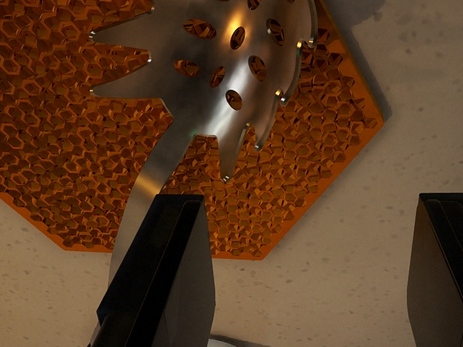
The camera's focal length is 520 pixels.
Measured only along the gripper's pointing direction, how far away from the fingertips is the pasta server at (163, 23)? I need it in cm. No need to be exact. 10
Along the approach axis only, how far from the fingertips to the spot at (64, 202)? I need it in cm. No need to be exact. 13
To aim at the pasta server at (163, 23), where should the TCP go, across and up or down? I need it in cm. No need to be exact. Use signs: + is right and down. [-5, -1]
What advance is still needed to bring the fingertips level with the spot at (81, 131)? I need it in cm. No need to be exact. 12
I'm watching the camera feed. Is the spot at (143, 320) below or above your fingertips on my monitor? below
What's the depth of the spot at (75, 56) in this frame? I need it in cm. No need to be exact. 19
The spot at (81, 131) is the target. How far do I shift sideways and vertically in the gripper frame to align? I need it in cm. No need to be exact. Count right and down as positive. [-9, 4]
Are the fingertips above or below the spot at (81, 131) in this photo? below
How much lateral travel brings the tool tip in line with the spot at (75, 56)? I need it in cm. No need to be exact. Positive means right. -8
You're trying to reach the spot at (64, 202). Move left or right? left
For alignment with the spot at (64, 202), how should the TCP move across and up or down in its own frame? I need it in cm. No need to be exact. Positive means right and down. [-11, 7]
